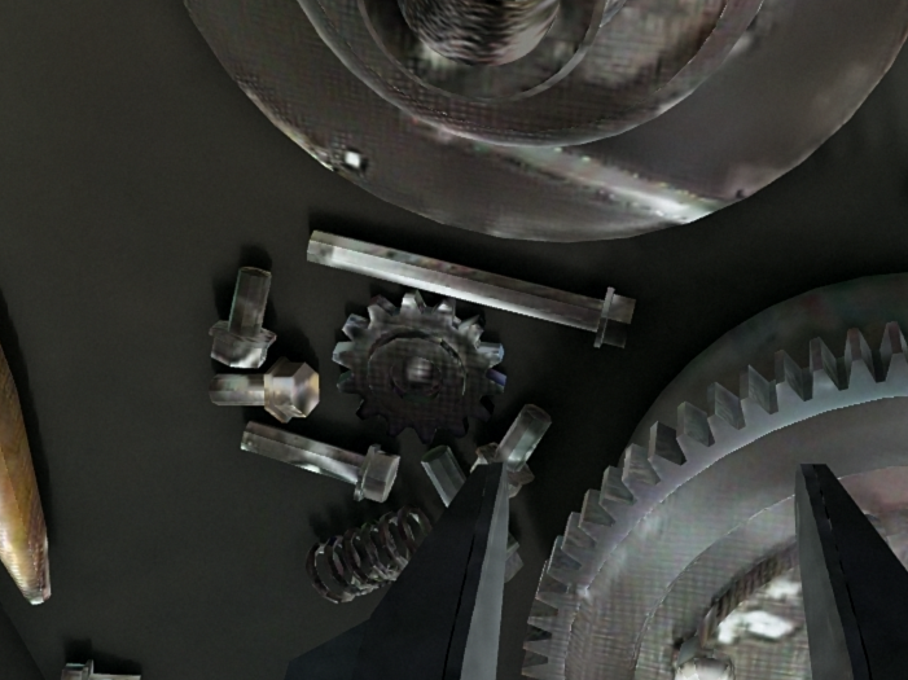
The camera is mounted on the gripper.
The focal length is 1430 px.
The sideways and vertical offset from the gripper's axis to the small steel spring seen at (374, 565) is five centimetres to the left and eight centimetres down.
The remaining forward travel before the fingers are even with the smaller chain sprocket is eight centimetres.
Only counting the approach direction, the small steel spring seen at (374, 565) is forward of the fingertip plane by eight centimetres.
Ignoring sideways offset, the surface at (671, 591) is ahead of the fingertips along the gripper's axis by five centimetres.
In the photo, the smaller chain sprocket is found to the left of the gripper.
